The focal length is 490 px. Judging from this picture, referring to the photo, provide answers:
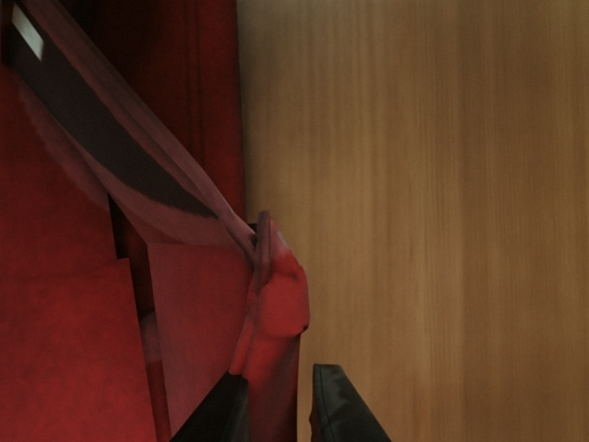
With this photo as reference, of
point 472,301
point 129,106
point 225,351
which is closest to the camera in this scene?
point 129,106

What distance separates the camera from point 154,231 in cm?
14.1

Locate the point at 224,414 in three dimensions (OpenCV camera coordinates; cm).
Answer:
(-1.0, 2.9, 7.4)

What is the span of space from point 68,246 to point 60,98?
4.4cm

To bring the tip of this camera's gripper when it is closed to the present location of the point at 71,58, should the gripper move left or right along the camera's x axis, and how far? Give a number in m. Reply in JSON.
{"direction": "left", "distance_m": 0.045}

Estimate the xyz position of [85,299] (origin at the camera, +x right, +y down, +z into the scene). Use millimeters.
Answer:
(-62, 23, 146)

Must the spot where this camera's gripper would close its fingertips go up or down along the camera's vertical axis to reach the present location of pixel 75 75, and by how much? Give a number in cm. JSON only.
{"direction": "up", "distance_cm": 6.5}

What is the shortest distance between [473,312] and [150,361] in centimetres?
13.1

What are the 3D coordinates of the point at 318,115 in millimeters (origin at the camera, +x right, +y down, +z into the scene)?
(9, -41, 190)

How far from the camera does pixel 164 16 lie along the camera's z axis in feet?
0.549

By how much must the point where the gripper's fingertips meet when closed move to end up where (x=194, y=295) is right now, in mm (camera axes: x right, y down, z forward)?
(-24, -14, 31)

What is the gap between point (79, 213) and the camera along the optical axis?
0.147m

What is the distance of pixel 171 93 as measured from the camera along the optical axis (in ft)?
0.545

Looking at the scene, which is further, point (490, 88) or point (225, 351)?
point (490, 88)

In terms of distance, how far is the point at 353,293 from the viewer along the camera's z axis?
7.45 inches

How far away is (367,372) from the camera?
0.189m

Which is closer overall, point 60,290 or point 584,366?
point 60,290

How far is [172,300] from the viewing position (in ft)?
0.456

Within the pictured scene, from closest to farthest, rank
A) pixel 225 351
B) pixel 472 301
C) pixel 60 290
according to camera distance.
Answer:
pixel 225 351 → pixel 60 290 → pixel 472 301

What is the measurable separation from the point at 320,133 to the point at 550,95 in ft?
0.394

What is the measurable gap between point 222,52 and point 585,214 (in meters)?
0.182

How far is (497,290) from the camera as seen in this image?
8.34 inches

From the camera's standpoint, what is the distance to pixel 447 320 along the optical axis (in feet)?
0.664

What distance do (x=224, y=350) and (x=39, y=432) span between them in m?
0.063

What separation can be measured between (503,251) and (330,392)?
6.19 inches

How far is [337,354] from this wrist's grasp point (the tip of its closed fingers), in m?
0.091

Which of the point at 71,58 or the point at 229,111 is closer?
the point at 71,58
